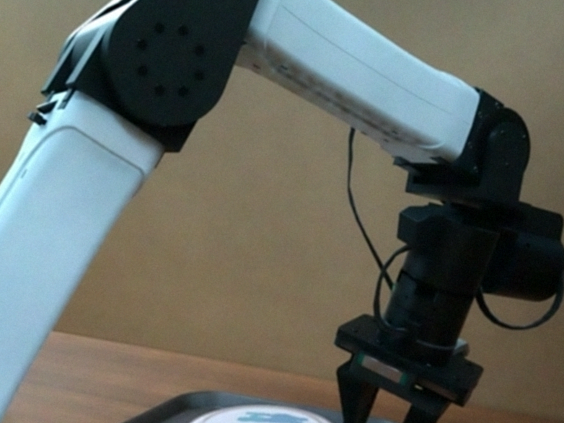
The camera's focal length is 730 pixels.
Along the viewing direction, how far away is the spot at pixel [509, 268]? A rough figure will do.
21 inches

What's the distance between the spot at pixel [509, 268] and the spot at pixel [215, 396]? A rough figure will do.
20 inches

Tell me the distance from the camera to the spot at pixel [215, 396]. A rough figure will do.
37 inches

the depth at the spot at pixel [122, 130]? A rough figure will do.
14 inches

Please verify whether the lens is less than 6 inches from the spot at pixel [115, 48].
nope

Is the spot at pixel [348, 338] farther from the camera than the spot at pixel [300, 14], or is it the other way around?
the spot at pixel [348, 338]

